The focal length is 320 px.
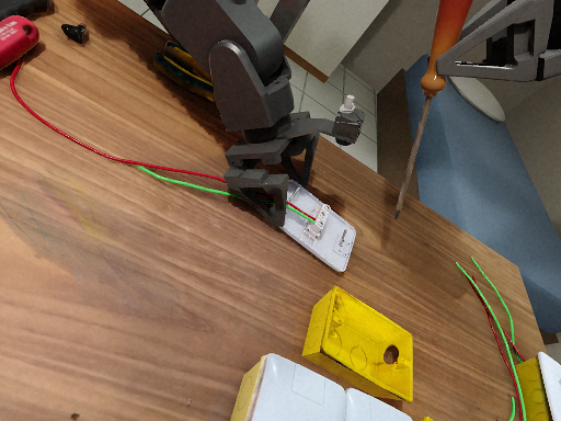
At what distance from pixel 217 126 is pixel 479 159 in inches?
77.03

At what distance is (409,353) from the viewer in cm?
34.5

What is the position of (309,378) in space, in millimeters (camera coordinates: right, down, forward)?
(23, 136, 259)

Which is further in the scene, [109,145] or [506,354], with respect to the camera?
[506,354]

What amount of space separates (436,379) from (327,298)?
20.5 centimetres

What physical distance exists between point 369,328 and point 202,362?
0.628 feet

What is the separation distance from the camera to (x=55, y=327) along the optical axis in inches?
9.28

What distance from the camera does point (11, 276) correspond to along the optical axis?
0.778ft

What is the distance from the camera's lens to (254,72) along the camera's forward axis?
0.287 m

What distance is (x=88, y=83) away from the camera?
35.8 cm

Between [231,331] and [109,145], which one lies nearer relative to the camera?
[231,331]

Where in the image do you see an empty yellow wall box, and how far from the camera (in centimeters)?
[347,351], 35.6 centimeters

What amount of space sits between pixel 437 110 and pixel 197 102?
6.579ft

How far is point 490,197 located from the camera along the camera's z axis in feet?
5.537

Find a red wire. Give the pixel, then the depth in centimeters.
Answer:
[114, 158], 32.3 centimeters

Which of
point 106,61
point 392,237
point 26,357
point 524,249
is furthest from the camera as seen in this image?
point 524,249

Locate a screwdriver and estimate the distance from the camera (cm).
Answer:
[434, 82], 30.3 cm

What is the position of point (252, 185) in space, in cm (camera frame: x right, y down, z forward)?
(-2.9, -2.5, 32.9)

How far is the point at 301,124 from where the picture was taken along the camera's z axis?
340mm

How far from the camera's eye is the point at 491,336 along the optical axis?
51.9 centimetres
